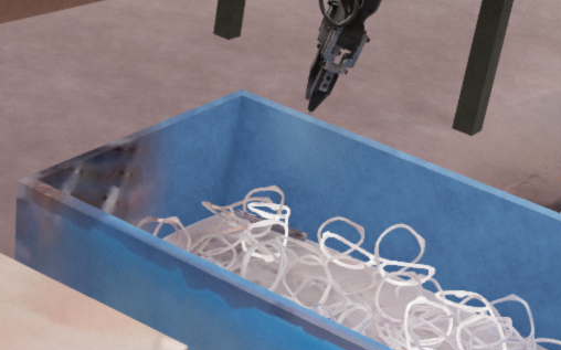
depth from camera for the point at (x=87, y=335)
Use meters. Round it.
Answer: 0.8
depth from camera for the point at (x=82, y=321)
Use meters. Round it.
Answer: 0.8
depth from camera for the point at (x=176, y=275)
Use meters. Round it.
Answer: 1.1
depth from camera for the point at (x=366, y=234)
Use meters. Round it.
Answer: 1.5
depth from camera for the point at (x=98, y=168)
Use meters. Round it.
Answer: 1.3
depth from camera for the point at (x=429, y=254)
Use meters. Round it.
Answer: 1.4
